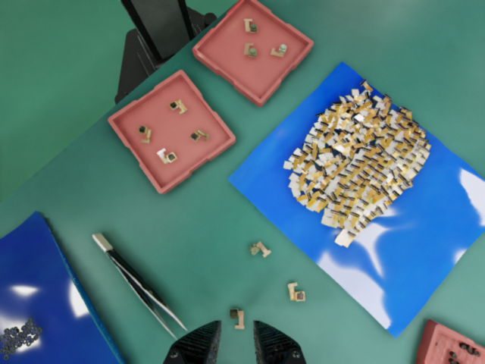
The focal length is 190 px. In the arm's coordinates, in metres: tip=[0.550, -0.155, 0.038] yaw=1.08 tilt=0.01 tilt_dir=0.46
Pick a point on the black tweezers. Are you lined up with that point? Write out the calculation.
Black tweezers: at (127, 271)
Going straight down, the gripper lands at: (237, 315)
Gap right in the picture ≈ -0.107 m
Gap up in the picture ≈ 0.043 m
Picture right, in the arm's axes = (cos(yaw), sin(yaw)) = (cos(1.08), sin(1.08)) = (0.471, 0.882)
Picture up, in the arm's axes = (-sin(yaw), cos(yaw)) = (-0.882, 0.471)
Move = gap right × picture right + gap up × picture up = -0.107 × (0.471, 0.882) + 0.043 × (-0.882, 0.471) = (-0.088, -0.074) m
New position = tip + move = (0.550, -0.155) + (-0.088, -0.074) = (0.462, -0.229) m
Length of the move = √((-0.088)² + (-0.074)²) = 0.115 m
Lined up (within 0.02 m)? 0.115 ≥ 0.02, so no
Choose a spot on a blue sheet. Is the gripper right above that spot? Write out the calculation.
Blue sheet: at (394, 202)
Going straight down, the gripper lands at: (237, 315)
Gap right in the picture ≈ 0.166 m
Gap up in the picture ≈ 0.110 m
Picture right, in the arm's axes = (cos(yaw), sin(yaw)) = (cos(1.08), sin(1.08)) = (0.471, 0.882)
Picture up, in the arm's axes = (-sin(yaw), cos(yaw)) = (-0.882, 0.471)
Move = gap right × picture right + gap up × picture up = 0.166 × (0.471, 0.882) + 0.110 × (-0.882, 0.471) = (-0.019, 0.198) m
New position = tip + move = (0.550, -0.155) + (-0.019, 0.198) = (0.531, 0.043) m
Length of the move = √((-0.019)² + 0.198²) = 0.199 m
Lined up (within 0.02 m)? 0.199 ≥ 0.02, so no
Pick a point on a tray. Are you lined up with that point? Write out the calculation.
Tray: at (246, 75)
Going straight down, the gripper lands at: (237, 315)
Gap right in the picture ≈ 0.007 m
Gap up in the picture ≈ 0.253 m
Picture right, in the arm's axes = (cos(yaw), sin(yaw)) = (cos(1.08), sin(1.08)) = (0.471, 0.882)
Picture up, in the arm's axes = (-sin(yaw), cos(yaw)) = (-0.882, 0.471)
Move = gap right × picture right + gap up × picture up = 0.007 × (0.471, 0.882) + 0.253 × (-0.882, 0.471) = (-0.220, 0.125) m
New position = tip + move = (0.550, -0.155) + (-0.220, 0.125) = (0.330, -0.030) m
Length of the move = √((-0.220)² + 0.125²) = 0.253 m
Lined up (within 0.02 m)? 0.253 ≥ 0.02, so no
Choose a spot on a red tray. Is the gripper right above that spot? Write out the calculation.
Red tray: at (439, 331)
Going straight down, the gripper lands at: (237, 315)
Gap right in the picture ≈ 0.190 m
Gap up in the picture ≈ -0.010 m
Picture right, in the arm's axes = (cos(yaw), sin(yaw)) = (cos(1.08), sin(1.08)) = (0.471, 0.882)
Picture up, in the arm's axes = (-sin(yaw), cos(yaw)) = (-0.882, 0.471)
Move = gap right × picture right + gap up × picture up = 0.190 × (0.471, 0.882) + (-0.010) × (-0.882, 0.471) = (0.098, 0.163) m
New position = tip + move = (0.550, -0.155) + (0.098, 0.163) = (0.648, 0.008) m
Length of the move = √(0.098² + 0.163²) = 0.190 m
Lined up (within 0.02 m)? 0.190 ≥ 0.02, so no
